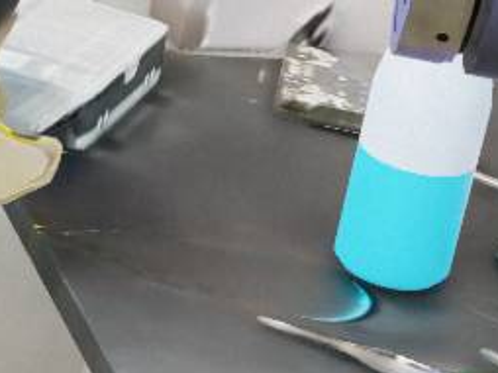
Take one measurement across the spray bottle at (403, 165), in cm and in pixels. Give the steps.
Physical size ≈ 7.1 cm
Edges: (355, 153), (472, 182)
Apparent size = √((472 − 355)² + (182 − 153)²) = 121 px
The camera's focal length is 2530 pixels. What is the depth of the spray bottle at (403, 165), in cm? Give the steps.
Distance = focal length × physical size ÷ apparent size = 2530 × 7.1 ÷ 121 = 148.5 cm
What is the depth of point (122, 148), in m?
1.63
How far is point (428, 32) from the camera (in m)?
0.97
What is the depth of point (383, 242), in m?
1.49
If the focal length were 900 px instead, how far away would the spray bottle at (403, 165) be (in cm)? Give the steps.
Distance = focal length × physical size ÷ apparent size = 900 × 7.1 ÷ 121 = 52.8 cm
